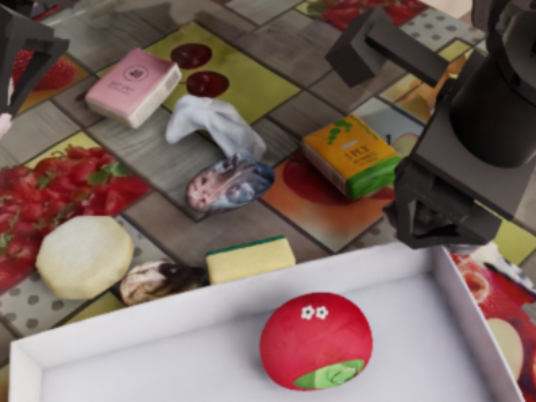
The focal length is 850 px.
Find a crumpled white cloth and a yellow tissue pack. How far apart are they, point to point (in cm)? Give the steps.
Crumpled white cloth: pixel (231, 128), depth ≈ 71.1 cm
Yellow tissue pack: pixel (367, 166), depth ≈ 67.9 cm
Difference in the image plane ≈ 11.9 cm
Depth difference = 71.1 - 67.9 = 3.2 cm
Total distance = sqrt(difference in the image plane^2 + depth difference^2) = sqrt(11.9^2 + 3.2^2) = 12.3 cm
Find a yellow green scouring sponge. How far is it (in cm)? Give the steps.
Position in the image: (251, 252)
Edge pixels: (208, 269), (289, 249)
Apparent span = sqrt((289 - 208)^2 + (269 - 249)^2) = 83 px
True span ≈ 5.8 cm
Distance from the camera = focal length * true span / apparent span = 850 * 5.8 / 83 = 59.4 cm
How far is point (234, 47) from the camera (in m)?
0.832
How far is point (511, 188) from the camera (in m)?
0.476
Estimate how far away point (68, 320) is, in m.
0.613
